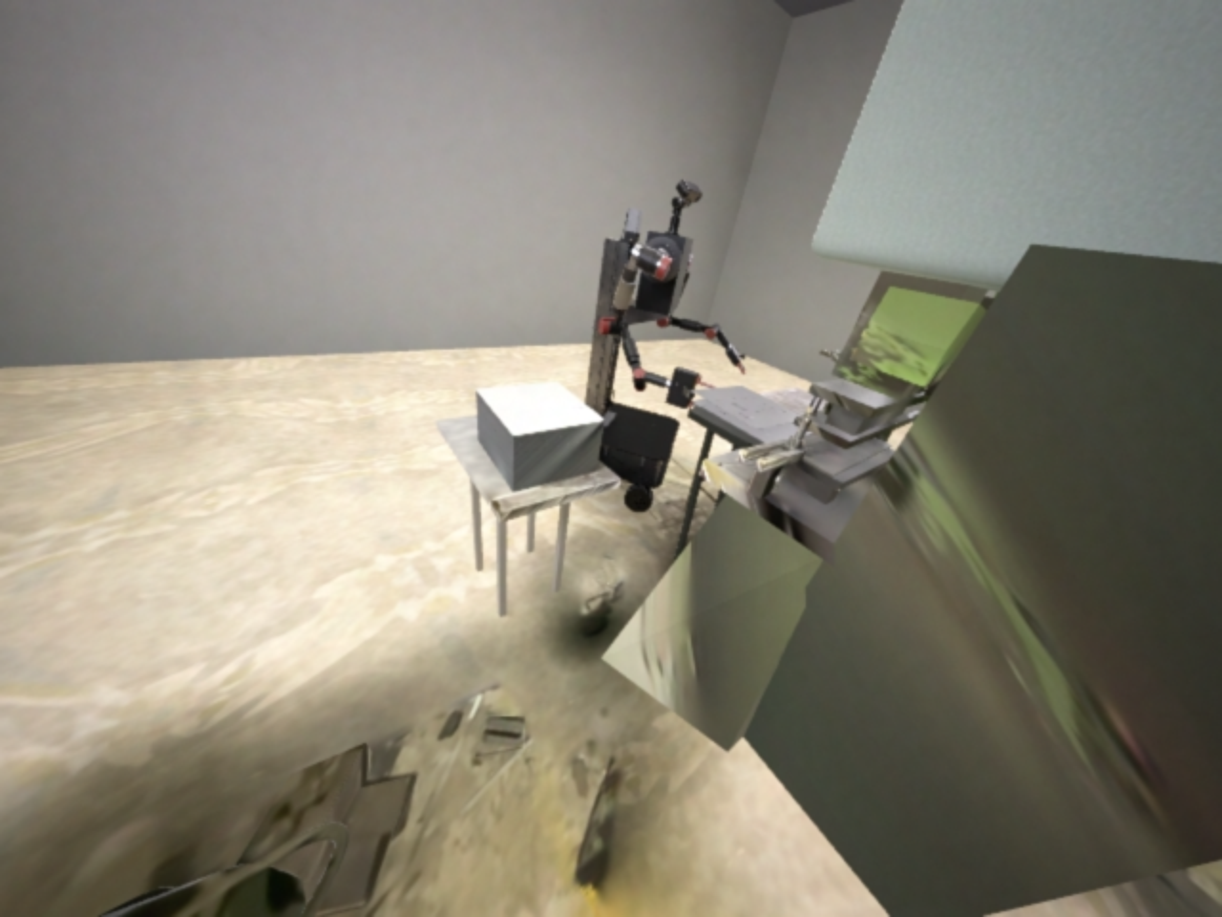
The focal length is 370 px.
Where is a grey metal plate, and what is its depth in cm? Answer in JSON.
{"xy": [726, 398], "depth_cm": 123.3}
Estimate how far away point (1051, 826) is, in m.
0.581
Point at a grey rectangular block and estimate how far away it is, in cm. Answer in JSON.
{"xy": [535, 465], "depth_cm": 95.9}
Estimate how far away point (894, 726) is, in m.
0.744
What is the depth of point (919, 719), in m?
0.703
